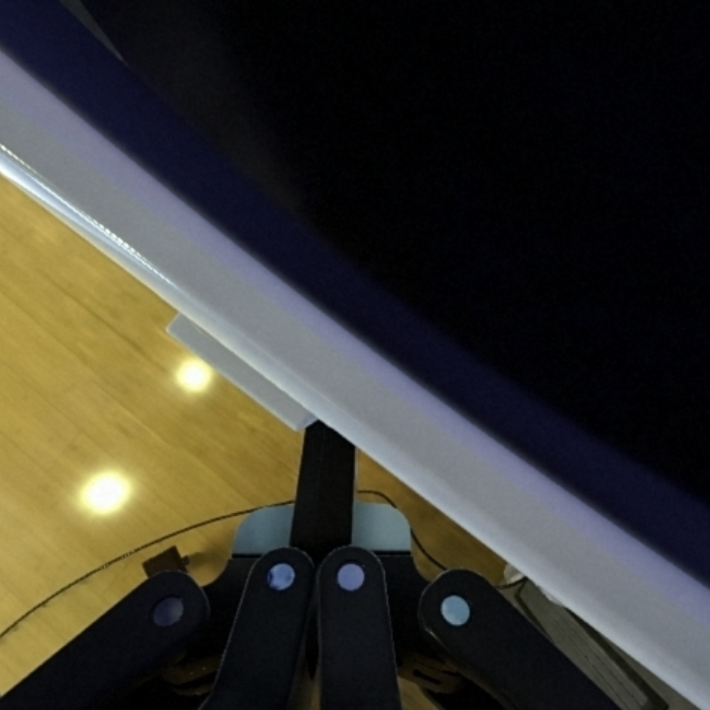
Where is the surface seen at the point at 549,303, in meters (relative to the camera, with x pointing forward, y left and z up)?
(0.322, -0.130, 0.035)

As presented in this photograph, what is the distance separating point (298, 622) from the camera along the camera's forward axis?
0.265ft

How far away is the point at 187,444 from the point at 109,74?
1.355 meters

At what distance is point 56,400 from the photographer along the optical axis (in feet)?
4.316

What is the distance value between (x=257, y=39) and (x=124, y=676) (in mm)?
301

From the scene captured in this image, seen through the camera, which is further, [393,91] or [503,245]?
[503,245]

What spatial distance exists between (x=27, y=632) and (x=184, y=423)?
2.074ft

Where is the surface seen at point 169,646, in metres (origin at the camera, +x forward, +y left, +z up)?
(0.079, 0.029, -0.046)

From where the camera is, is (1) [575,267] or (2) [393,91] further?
(1) [575,267]

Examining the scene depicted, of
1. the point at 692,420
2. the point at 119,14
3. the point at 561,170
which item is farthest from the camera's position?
the point at 119,14

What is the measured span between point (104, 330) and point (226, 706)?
4.666ft

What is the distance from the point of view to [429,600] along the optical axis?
0.082 meters

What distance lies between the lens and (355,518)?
0.101 meters

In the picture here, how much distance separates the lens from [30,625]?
1253 millimetres

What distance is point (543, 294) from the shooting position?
1.037 feet

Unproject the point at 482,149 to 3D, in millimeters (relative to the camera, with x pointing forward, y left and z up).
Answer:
(223, -59, 95)

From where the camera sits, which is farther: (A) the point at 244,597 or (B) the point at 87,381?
(B) the point at 87,381

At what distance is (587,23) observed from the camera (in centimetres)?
13.6

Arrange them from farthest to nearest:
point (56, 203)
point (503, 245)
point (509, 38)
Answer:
point (503, 245)
point (509, 38)
point (56, 203)

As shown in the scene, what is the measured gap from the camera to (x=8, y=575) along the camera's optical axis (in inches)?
50.01

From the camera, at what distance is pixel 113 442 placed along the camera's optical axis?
1.293m

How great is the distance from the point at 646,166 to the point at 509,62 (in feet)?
0.196

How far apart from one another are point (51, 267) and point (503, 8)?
1.495 metres
